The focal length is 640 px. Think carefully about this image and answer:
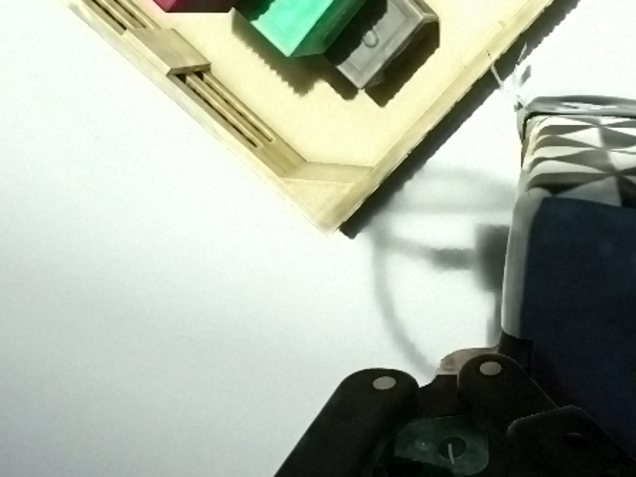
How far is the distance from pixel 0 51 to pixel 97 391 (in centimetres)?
25.7

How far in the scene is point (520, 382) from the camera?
0.105 m

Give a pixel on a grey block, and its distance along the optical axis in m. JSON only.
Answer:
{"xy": [402, 23], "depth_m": 0.358}

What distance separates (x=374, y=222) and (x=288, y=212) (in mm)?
60

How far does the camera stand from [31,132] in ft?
1.719

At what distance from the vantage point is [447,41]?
1.309 feet

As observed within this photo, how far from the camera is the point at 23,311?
1.906 feet

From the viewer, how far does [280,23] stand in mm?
327

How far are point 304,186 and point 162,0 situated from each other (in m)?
0.150

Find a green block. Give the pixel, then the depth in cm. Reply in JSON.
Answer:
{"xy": [310, 17], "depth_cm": 31.8}

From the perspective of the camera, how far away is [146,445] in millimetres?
592

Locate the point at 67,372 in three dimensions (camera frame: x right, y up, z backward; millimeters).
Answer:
(-181, -110, -590)

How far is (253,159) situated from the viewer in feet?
1.363

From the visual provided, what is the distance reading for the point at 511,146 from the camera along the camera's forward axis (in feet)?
1.344

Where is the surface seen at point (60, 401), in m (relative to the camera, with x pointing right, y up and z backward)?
(-0.191, -0.136, -0.602)
